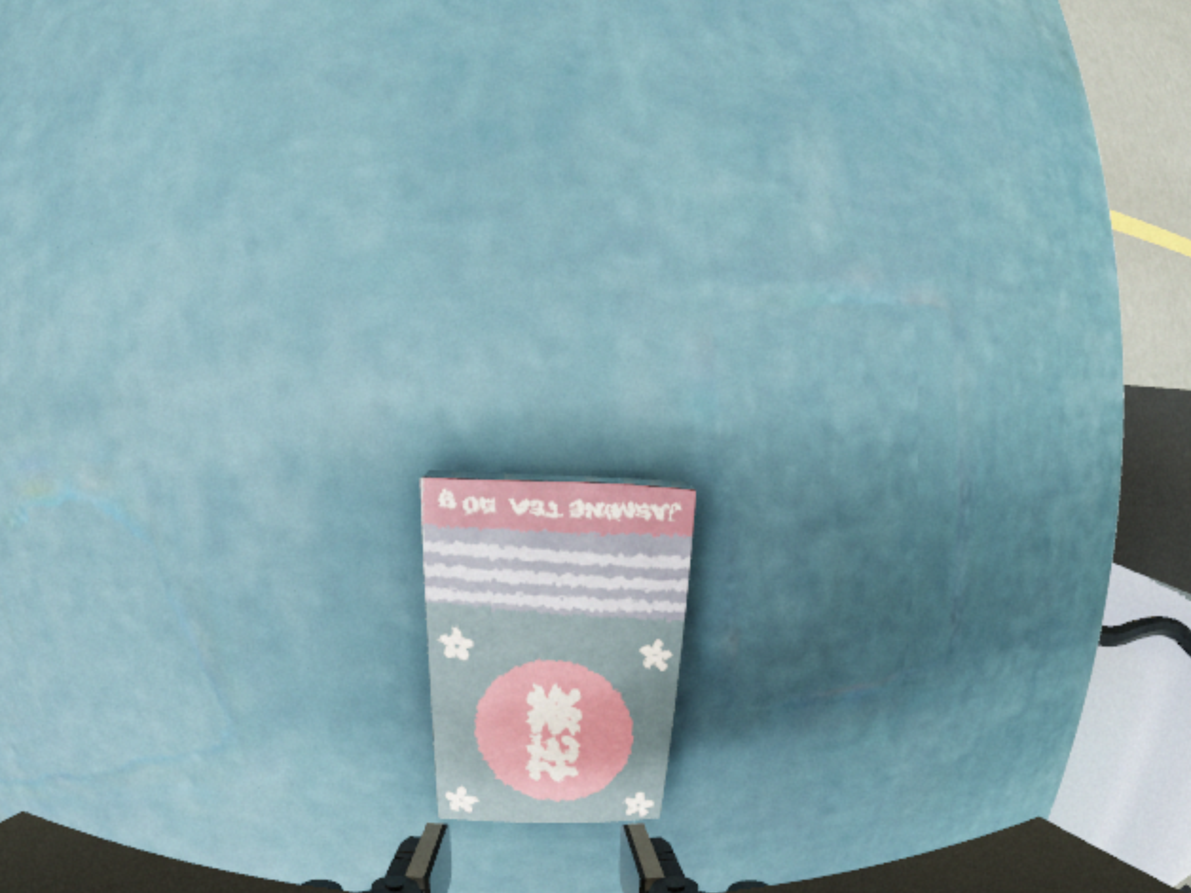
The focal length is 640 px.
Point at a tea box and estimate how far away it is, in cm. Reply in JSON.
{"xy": [541, 662], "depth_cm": 22.6}
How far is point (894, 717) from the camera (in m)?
0.25
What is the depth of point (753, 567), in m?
0.24
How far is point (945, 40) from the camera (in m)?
0.20
